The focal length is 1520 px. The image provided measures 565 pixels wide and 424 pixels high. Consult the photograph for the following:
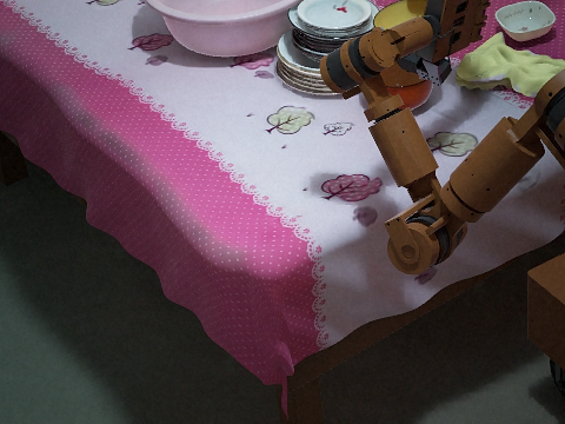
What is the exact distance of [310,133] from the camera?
8.815ft

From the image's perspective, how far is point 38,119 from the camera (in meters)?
3.05

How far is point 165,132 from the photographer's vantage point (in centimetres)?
271.3

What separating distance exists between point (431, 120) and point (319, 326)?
1.443 ft

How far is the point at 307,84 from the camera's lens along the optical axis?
2825mm

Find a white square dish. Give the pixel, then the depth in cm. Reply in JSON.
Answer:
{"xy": [529, 18], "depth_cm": 292.3}

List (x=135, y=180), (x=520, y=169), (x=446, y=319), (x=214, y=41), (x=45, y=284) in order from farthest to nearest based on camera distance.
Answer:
(x=45, y=284) > (x=446, y=319) > (x=214, y=41) > (x=135, y=180) > (x=520, y=169)

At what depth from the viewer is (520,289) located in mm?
3132

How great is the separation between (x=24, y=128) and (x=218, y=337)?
2.661 ft

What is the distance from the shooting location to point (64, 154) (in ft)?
9.83

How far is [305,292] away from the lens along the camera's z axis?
2.49 metres

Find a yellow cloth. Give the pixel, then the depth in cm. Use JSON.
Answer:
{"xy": [492, 64], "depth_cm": 278.4}

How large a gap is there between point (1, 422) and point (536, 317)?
1057 mm

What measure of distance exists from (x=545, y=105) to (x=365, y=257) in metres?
0.51

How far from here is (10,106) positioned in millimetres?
3130

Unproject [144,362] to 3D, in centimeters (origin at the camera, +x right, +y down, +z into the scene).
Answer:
(-28.0, 30.3, 306.5)

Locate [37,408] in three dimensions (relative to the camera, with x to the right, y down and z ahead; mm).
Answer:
(-484, 386, 2989)

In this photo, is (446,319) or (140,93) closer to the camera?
(140,93)

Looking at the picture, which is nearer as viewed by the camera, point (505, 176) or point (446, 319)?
point (505, 176)
